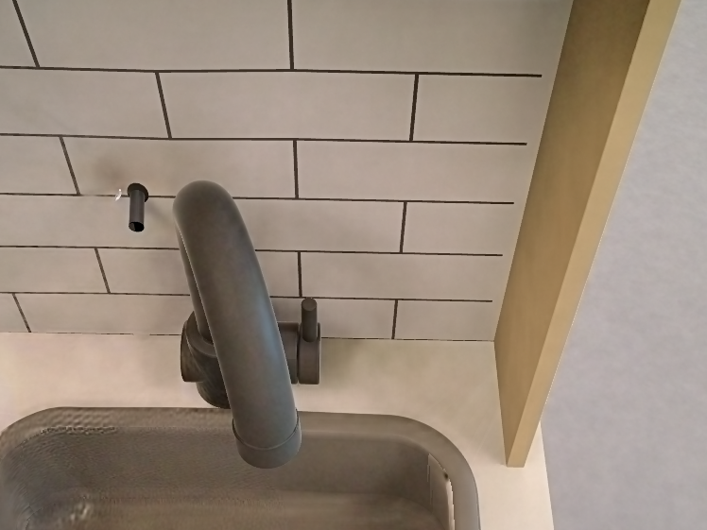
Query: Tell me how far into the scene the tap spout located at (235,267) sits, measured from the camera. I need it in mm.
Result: 334 millimeters
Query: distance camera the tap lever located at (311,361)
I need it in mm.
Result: 470 millimeters
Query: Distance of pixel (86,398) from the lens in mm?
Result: 499 millimeters
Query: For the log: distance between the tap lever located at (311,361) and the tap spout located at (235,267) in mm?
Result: 144 millimeters
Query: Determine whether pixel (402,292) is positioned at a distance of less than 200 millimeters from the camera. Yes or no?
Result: No
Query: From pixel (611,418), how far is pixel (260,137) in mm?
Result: 982 millimeters
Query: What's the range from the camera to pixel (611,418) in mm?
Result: 1278 millimeters
